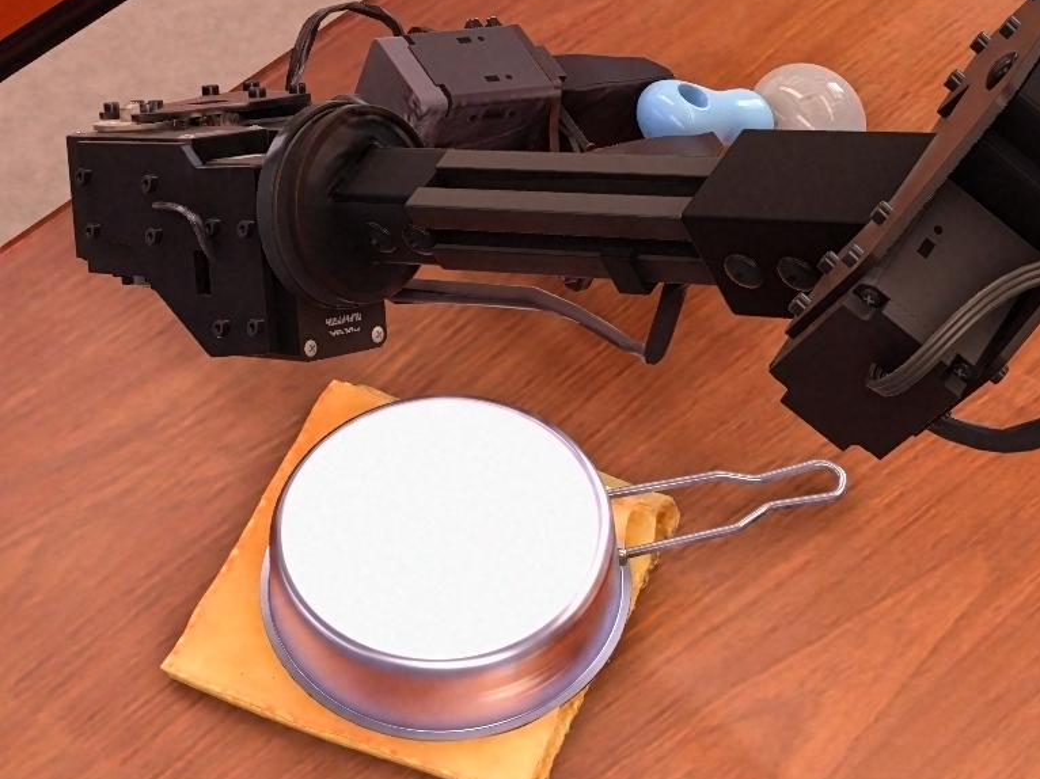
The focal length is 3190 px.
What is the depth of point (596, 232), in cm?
69.5
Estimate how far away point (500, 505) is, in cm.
83.1
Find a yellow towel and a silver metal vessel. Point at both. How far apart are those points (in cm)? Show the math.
Yellow towel: pixel (257, 679), depth ≈ 83.1 cm
Silver metal vessel: pixel (458, 559), depth ≈ 82.0 cm
Gap in the image plane ≈ 6.2 cm
Depth gap = 83.1 − 82.0 = 1.1 cm
Distance = √(gap in the image plane² + depth gap²) = √(6.2² + 1.1²) = 6.3 cm
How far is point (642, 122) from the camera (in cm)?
89.4
